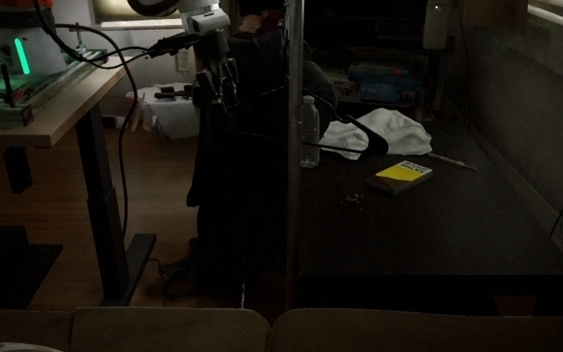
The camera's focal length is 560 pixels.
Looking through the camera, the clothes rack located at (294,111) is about 1.03 metres away.
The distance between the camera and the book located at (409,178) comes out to 1.45 metres.
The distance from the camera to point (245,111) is 1.68 metres.
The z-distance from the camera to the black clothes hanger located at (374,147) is 1.14 metres.
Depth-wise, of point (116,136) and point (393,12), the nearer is point (393,12).
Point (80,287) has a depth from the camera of 1.81 metres.
